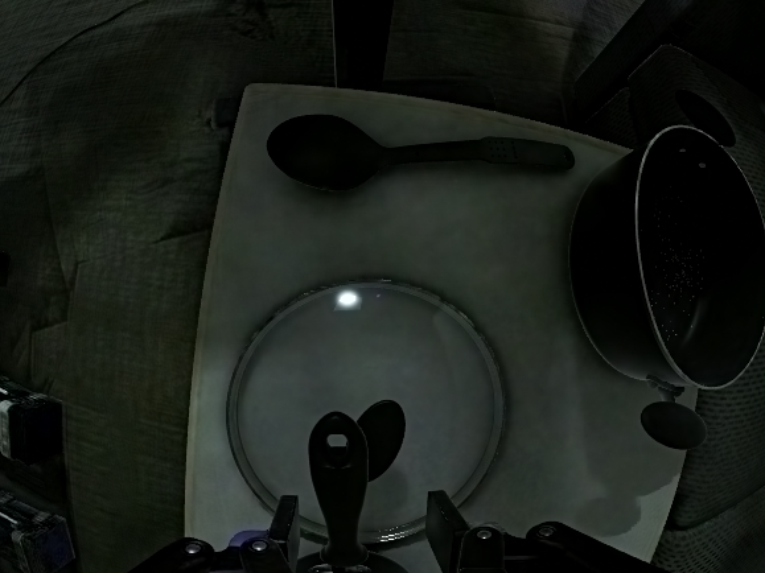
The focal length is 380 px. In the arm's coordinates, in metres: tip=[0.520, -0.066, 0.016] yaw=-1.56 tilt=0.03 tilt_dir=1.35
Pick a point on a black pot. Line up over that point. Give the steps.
Black pot: at (654, 281)
Spot straight below the gripper: (357, 459)
Gap right in the picture ≈ 0.323 m
Gap up in the picture ≈ 0.103 m
Picture right, in the arm's axes = (cos(yaw), sin(yaw)) = (cos(-1.56), sin(-1.56)) = (0.011, -1.000)
Picture up, in the arm's axes = (-sin(yaw), cos(yaw)) = (1.000, 0.011)
Move = gap right × picture right + gap up × picture up = 0.323 × (0.011, -1.000) + 0.103 × (1.000, 0.011) = (0.107, -0.322) m
Goal = tip + move = (0.520, -0.066) + (0.107, -0.322) = (0.627, -0.388) m
Distance to move = √(0.107² + (-0.322)²) = 0.339 m
Lined up before the move (within 0.02 m)? 0.339 ≥ 0.02, so no
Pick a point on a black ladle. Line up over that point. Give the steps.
Black ladle: at (340, 141)
Spot straight below the gripper: (357, 459)
Gap right in the picture ≈ -0.011 m
Gap up in the picture ≈ 0.231 m
Picture right, in the arm's axes = (cos(yaw), sin(yaw)) = (cos(-1.56), sin(-1.56)) = (0.011, -1.000)
Picture up, in the arm's axes = (-sin(yaw), cos(yaw)) = (1.000, 0.011)
Move = gap right × picture right + gap up × picture up = -0.011 × (0.011, -1.000) + 0.231 × (1.000, 0.011) = (0.231, 0.014) m
Goal = tip + move = (0.520, -0.066) + (0.231, 0.014) = (0.751, -0.052) m
Distance to move = √(0.231² + 0.014²) = 0.231 m
Lined up before the move (within 0.02 m)? 0.231 ≥ 0.02, so no
